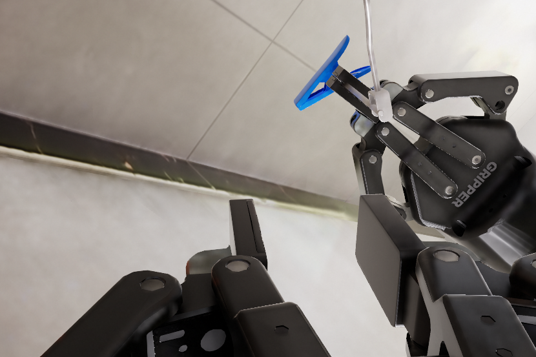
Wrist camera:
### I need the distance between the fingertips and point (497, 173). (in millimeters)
About 256 millimeters.

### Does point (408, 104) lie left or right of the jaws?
It's right for point (408, 104).

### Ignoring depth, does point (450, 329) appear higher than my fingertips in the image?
No.

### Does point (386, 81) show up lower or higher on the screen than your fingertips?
Point (386, 81) is higher in the image.

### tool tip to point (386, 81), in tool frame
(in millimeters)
That's 86 millimeters right, 0 millimeters up and 206 millimeters forward.

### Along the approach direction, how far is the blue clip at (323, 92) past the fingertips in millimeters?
Roughly 252 millimeters ahead of the tips.

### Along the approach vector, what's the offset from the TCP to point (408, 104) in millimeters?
Looks like 198 millimeters.

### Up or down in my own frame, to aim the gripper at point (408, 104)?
In the end effector's frame, the vertical direction toward point (408, 104) is down.

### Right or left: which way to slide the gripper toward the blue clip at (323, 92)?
Looks like right.

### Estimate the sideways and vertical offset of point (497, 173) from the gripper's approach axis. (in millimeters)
The in-plane displacement from the gripper axis to point (497, 173) amounts to 161 millimeters right and 56 millimeters down.

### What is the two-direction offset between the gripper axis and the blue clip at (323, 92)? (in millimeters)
To center the blue clip at (323, 92) on the tool axis, the gripper moves 58 millimeters right and 16 millimeters down.

